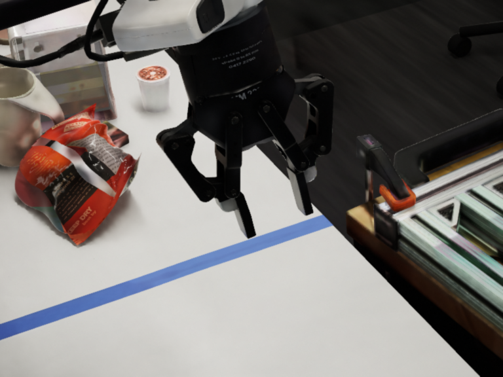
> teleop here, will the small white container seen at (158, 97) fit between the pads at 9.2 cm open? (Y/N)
Y
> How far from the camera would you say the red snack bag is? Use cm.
Roughly 124 cm from the viewpoint.
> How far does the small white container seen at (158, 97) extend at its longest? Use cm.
6 cm end to end.
